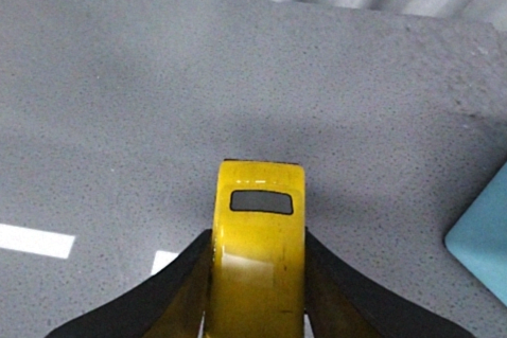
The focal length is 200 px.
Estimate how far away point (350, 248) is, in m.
0.189
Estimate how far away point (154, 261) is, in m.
0.188
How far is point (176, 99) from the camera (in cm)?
23.6
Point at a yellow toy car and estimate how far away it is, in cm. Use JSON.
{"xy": [250, 287], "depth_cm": 7.0}
